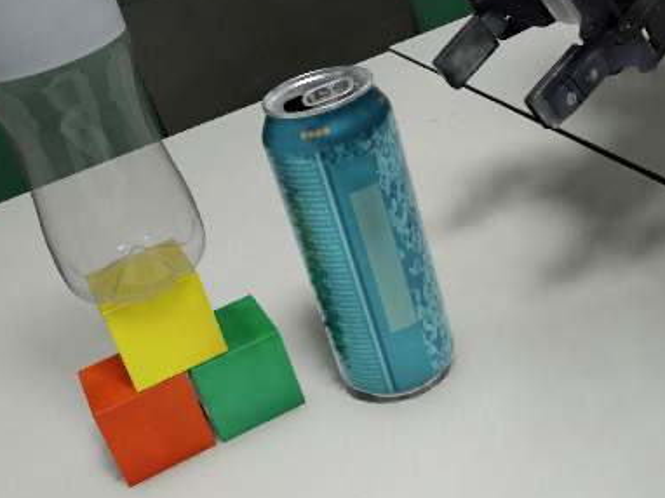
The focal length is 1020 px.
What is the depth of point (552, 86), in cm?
48.2
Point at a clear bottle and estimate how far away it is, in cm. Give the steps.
Location: (134, 241)
Edge pixels: (3, 133), (135, 70)
Size in pixels = √((135 − 3)² + (133 − 70)²) = 146 px
Physical size ≈ 6.3 cm
Distance = focal length × physical size / size in pixels = 1020 × 6.3 / 146 = 44.0 cm
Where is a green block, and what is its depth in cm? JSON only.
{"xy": [253, 338], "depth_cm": 52.9}
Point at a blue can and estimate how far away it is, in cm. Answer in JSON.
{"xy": [329, 115], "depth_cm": 46.0}
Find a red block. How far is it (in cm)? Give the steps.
Location: (150, 437)
Edge pixels: (101, 430), (191, 386)
Size in pixels = √((191 − 101)² + (430 − 386)²) = 100 px
Physical size ≈ 4.8 cm
Distance = focal length × physical size / size in pixels = 1020 × 4.8 / 100 = 49.0 cm
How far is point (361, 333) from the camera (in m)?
0.51
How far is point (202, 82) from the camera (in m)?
1.96
